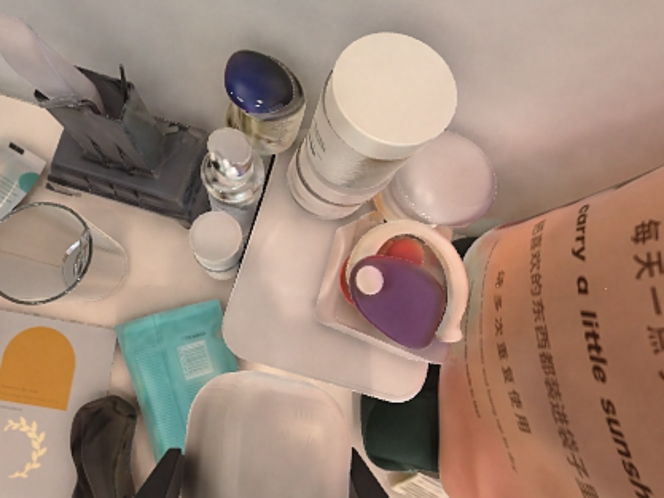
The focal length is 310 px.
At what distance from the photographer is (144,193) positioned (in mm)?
252

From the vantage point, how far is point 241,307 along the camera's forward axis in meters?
0.214

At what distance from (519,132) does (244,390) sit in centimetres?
24.3

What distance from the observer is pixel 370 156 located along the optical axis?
160 millimetres

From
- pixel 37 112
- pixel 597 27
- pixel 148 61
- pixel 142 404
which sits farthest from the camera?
pixel 37 112

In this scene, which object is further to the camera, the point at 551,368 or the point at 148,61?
the point at 148,61

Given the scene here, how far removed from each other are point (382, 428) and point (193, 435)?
0.232m

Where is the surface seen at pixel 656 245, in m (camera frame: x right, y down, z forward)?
(0.123, -0.001, 0.159)

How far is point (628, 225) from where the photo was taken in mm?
171

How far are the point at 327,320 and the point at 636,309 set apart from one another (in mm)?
142

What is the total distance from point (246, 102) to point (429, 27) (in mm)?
104

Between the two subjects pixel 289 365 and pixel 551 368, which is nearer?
pixel 551 368

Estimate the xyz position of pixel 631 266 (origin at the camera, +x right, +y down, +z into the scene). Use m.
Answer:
(0.119, 0.007, 0.164)

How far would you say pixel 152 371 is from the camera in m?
0.258

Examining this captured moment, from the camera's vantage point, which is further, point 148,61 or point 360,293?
point 148,61

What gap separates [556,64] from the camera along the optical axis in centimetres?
19.1

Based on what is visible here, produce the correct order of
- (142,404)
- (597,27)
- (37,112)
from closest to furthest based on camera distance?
1. (597,27)
2. (142,404)
3. (37,112)

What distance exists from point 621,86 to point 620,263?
0.323 ft

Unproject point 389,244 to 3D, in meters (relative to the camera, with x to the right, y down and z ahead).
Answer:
(0.032, -0.003, 0.226)

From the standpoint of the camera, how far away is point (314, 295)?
0.232 m

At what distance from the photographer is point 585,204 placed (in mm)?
208

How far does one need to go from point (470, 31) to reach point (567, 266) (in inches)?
5.08

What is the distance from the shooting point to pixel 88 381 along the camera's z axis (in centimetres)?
24.9
